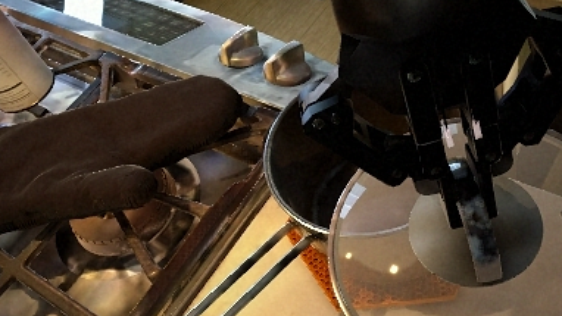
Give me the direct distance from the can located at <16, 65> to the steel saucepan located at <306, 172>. 35.8 centimeters.
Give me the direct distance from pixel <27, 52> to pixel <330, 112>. 55.1 centimeters.
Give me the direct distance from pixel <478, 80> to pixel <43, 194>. 44.2 centimeters.
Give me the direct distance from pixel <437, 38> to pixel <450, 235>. 13.0 centimeters.
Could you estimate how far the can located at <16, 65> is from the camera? 70.0 centimeters.
